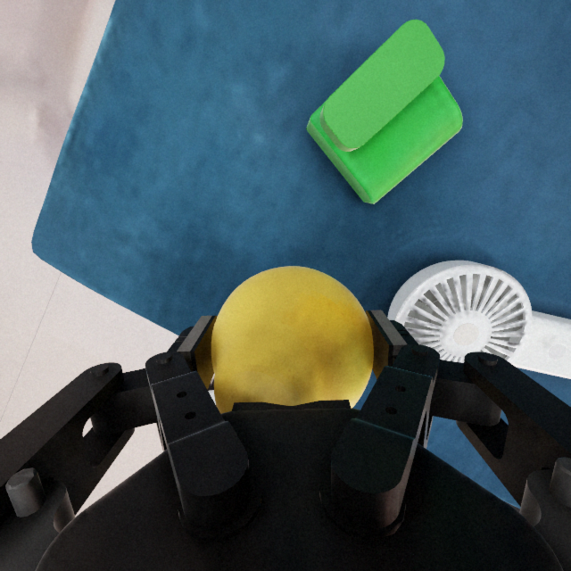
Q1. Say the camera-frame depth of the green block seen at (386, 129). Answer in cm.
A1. From the lens, the green block seen at (386, 129) is about 17.0 cm away.

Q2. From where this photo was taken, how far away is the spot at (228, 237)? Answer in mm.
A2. The spot at (228, 237) sits 224 mm from the camera.

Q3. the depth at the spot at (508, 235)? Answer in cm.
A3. The spot at (508, 235) appears at a camera distance of 22.3 cm.

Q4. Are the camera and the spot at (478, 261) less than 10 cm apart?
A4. No

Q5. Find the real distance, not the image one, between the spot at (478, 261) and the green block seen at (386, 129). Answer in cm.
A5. The distance from the spot at (478, 261) to the green block seen at (386, 129) is 12.4 cm.

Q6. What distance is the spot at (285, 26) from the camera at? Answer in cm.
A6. Along the camera's viewing axis, the spot at (285, 26) is 18.5 cm out.

